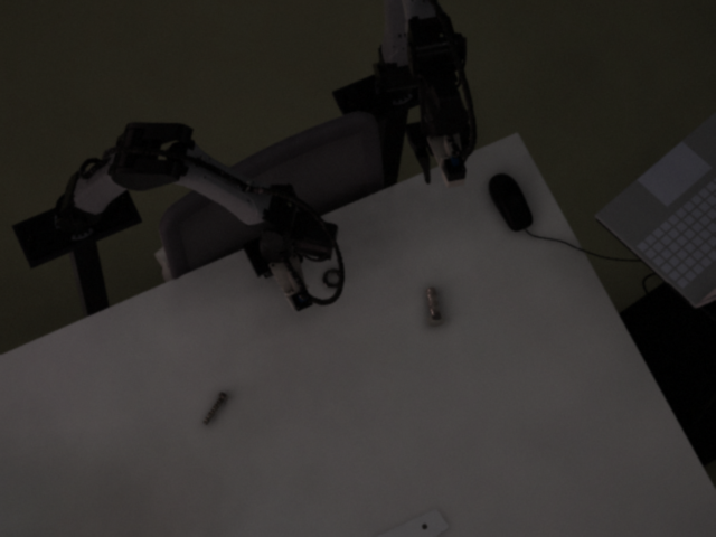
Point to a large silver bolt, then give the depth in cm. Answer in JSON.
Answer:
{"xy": [434, 305], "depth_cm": 351.2}

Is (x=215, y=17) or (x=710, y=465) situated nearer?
(x=710, y=465)

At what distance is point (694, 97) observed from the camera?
4515mm

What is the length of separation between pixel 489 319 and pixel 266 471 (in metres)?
0.47

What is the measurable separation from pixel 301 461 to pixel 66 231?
0.57 metres

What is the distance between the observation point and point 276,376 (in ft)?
11.40

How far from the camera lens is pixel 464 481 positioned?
3.43 meters

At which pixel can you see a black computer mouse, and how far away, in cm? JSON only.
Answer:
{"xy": [505, 204], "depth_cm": 357.3}

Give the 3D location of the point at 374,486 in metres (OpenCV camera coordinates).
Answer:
(0.027, 0.367, 3.416)

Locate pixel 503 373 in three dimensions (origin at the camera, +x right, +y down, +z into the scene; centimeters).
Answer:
(25.2, 18.0, 349.7)

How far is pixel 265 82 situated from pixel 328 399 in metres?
1.21

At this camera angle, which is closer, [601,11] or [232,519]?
[232,519]

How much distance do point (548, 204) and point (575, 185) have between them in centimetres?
83.1

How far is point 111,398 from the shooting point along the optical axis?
344.8 centimetres

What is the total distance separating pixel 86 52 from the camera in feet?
14.72

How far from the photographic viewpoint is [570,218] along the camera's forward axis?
4.40 m

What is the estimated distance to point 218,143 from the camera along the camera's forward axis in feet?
14.51

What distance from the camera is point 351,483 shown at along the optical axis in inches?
134.48

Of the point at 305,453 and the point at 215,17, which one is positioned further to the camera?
the point at 215,17
